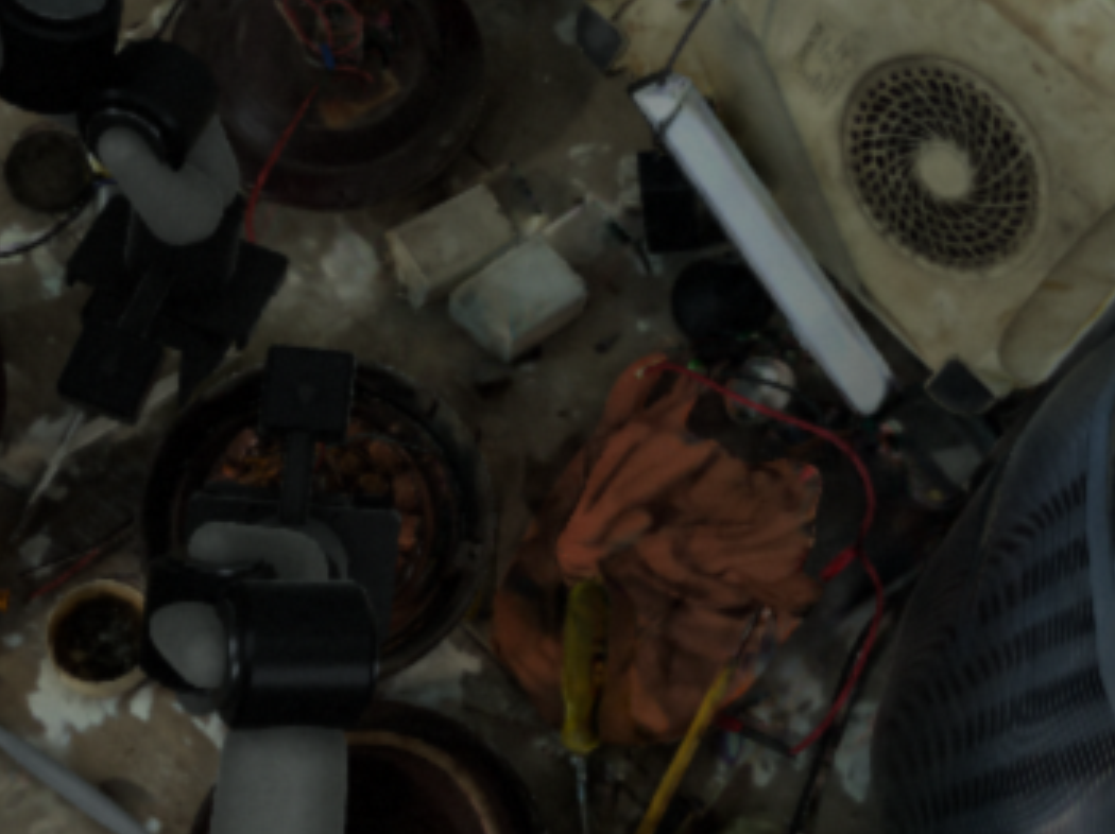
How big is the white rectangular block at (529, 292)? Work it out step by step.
Actual span ≈ 7.6 cm
Opposite edges: (468, 336), (568, 264)
Span in the image = sqrt((568 - 468)^2 + (336 - 264)^2) = 123 px
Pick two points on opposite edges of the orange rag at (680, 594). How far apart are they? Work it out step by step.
Actual span ≈ 16.6 cm
Opposite edges: (548, 493), (768, 662)
Span in the image = sqrt((768 - 548)^2 + (662 - 493)^2) = 277 px
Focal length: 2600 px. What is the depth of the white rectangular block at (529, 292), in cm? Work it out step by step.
Distance = focal length * actual span / span in the image = 2600 * 7.6 / 123 = 160.7 cm
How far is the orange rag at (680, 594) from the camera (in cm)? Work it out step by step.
Distance = focal length * actual span / span in the image = 2600 * 16.6 / 277 = 155.8 cm
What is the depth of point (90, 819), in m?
1.430
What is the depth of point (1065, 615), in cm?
122.4
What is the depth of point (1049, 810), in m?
1.231
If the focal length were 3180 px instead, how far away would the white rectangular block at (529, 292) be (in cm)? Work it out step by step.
Distance = focal length * actual span / span in the image = 3180 * 7.6 / 123 = 196.5 cm
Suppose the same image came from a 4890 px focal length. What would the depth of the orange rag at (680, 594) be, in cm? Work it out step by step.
Distance = focal length * actual span / span in the image = 4890 * 16.6 / 277 = 293.0 cm
